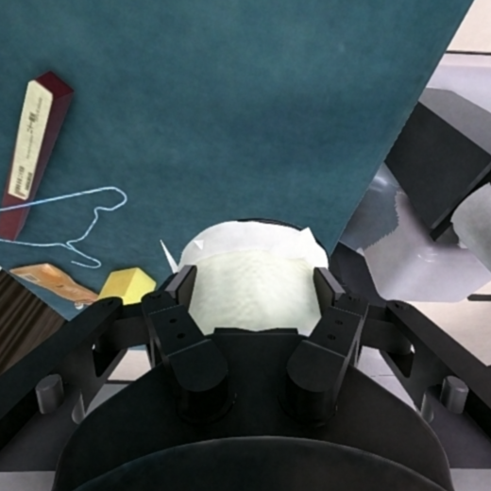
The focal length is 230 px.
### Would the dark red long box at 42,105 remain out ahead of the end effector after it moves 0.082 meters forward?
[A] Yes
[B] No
[A] Yes

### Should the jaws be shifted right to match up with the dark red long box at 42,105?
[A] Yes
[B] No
[B] No

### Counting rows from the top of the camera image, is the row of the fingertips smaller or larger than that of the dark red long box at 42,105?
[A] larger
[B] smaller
[A] larger

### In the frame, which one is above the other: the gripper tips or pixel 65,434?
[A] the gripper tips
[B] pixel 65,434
[A] the gripper tips

